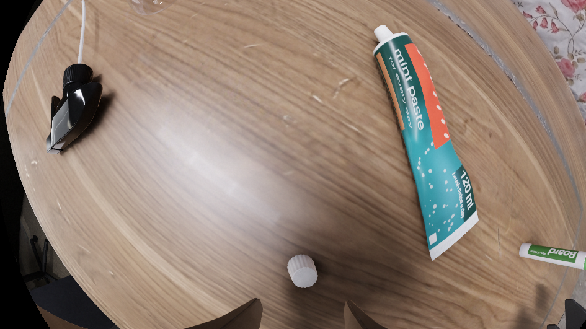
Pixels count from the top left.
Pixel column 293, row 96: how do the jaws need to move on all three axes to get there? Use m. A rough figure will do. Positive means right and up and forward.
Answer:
[-0.01, 0.09, 0.09]
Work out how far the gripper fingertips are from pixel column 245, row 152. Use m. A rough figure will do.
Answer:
0.10
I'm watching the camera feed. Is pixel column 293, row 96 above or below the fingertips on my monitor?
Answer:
above
